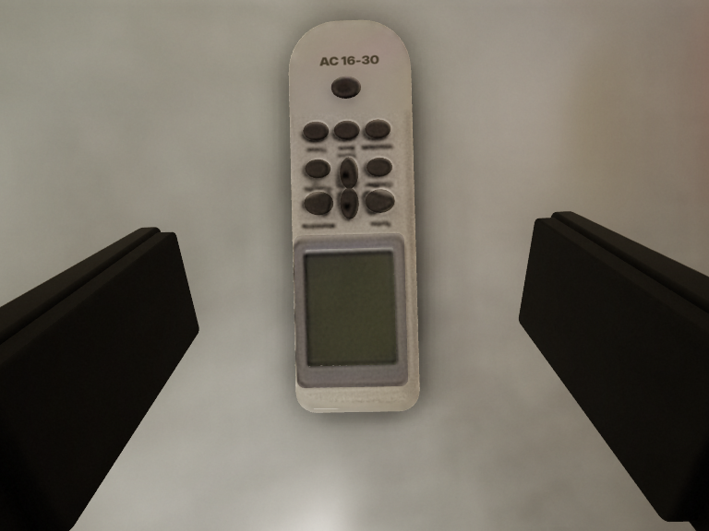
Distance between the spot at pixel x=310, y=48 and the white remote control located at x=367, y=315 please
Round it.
4 inches
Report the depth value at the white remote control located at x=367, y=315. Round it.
5 inches
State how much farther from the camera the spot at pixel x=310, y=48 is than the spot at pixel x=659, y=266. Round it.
3 inches
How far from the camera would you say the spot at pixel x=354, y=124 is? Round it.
5 inches
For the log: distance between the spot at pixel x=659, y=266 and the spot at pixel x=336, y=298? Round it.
4 inches
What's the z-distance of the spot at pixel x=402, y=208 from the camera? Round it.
5 inches
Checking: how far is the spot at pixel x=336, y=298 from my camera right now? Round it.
5 inches
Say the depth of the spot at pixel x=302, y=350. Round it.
5 inches
